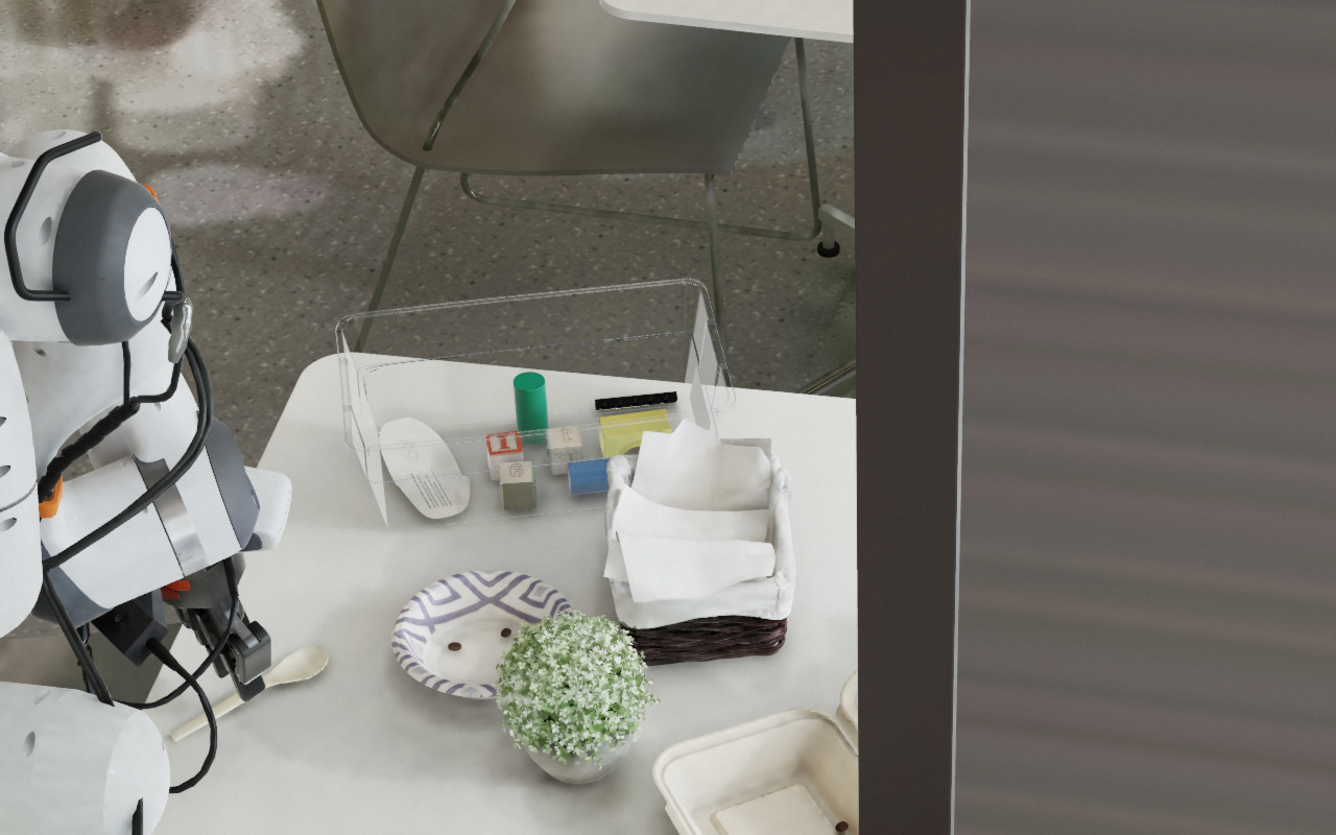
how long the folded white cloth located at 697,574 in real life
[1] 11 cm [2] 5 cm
1
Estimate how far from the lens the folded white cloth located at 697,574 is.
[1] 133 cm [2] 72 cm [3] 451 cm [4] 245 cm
4
